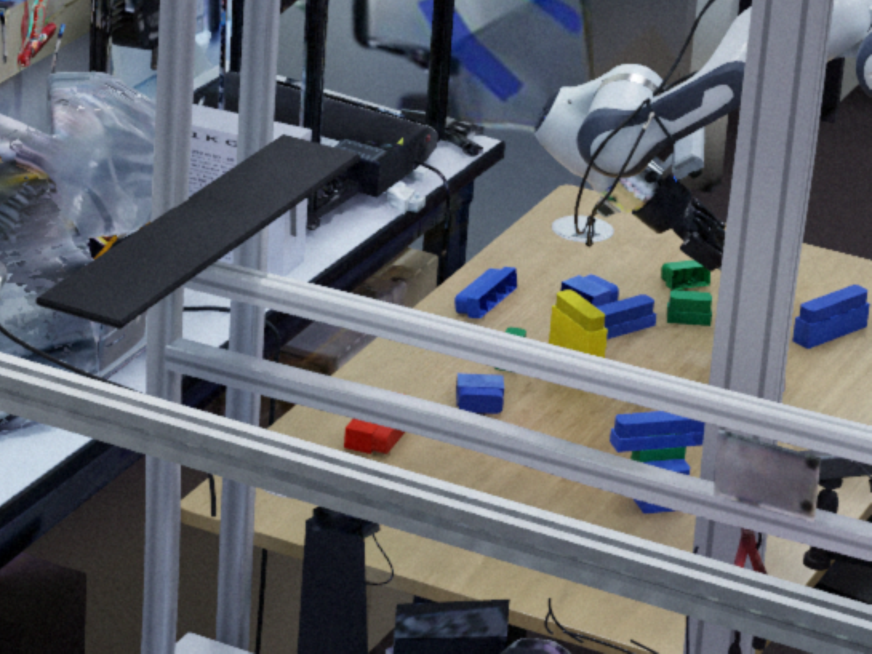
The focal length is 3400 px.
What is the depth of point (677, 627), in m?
4.105
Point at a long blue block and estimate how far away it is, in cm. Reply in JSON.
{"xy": [488, 283], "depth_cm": 487.8}
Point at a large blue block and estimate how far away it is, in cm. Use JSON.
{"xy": [812, 325], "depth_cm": 480.2}
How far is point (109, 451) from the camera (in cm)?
443.9
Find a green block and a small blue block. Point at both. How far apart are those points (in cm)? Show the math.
Green block: pixel (684, 304), depth ≈ 485.6 cm
Small blue block: pixel (479, 394), depth ≈ 456.8 cm
Difference in the image plane ≈ 32.5 cm
Depth difference = 485.6 - 456.8 = 28.8 cm
Straight-line distance = √(difference in the image plane² + depth difference²) = √(32.5² + 28.8²) = 43.4 cm
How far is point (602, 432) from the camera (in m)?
4.553
